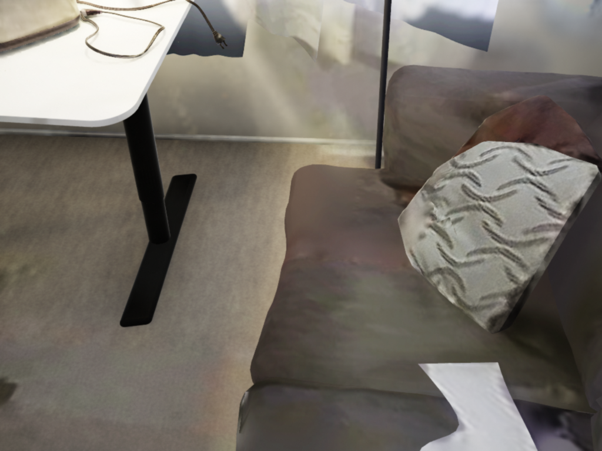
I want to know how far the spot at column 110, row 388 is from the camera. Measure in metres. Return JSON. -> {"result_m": 1.7}
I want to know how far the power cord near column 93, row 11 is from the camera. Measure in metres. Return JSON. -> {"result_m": 1.6}
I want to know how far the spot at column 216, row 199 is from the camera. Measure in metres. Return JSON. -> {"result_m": 2.2}
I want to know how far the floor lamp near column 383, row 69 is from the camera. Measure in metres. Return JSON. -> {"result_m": 1.9}
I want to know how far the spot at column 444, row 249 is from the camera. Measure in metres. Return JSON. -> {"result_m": 1.3}
